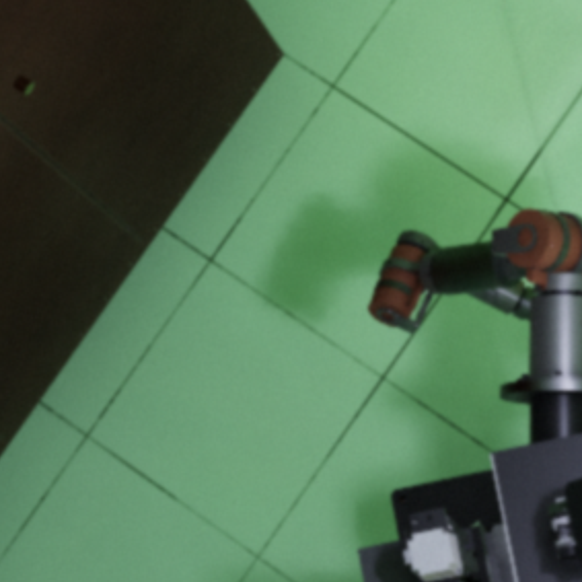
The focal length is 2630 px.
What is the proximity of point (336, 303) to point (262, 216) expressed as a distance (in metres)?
0.22

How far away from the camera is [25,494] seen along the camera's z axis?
4.90 meters

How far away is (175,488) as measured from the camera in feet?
15.91

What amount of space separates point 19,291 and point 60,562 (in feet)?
2.08

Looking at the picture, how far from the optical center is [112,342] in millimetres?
4928

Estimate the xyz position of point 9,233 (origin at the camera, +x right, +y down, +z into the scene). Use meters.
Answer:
(-0.458, -0.093, 4.295)

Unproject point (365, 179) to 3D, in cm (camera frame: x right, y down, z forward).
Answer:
(13.8, -20.7, 489.6)

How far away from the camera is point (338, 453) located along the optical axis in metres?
4.80

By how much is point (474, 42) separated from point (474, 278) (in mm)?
1100

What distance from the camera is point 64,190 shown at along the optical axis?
14.401ft

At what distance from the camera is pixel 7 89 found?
3.97 m

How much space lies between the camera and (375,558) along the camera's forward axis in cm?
355.6

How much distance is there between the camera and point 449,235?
190.70 inches

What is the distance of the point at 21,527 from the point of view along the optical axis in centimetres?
489.1

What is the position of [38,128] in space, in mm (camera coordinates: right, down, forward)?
(-397, -255, 4151)
